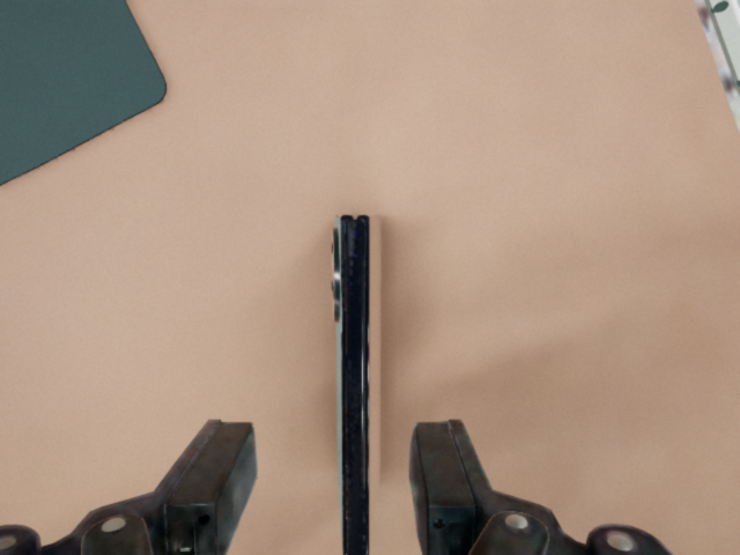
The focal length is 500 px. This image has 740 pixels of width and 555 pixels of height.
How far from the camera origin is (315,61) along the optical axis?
0.881 feet

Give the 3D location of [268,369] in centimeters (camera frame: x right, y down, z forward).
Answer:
(-5.9, 5.4, 29.2)

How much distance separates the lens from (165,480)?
4.93 inches

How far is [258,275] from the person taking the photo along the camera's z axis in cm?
28.4

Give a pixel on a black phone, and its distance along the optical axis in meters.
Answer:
(363,297), 0.211 meters

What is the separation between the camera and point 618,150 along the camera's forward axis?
0.904ft

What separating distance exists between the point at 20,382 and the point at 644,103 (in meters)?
0.387

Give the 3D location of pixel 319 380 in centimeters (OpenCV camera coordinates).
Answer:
(-2.9, 6.1, 29.3)

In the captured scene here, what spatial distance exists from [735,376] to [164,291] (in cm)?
33.6

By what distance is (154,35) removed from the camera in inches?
10.48

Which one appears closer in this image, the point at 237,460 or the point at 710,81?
the point at 237,460

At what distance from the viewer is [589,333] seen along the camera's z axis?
0.950 feet

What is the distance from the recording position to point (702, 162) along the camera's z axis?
0.908ft

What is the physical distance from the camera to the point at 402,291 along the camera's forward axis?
0.286 m

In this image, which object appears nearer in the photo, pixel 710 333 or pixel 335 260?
pixel 335 260

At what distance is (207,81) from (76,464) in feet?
0.776

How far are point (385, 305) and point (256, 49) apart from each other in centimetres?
15.6

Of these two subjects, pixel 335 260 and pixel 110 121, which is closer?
pixel 335 260
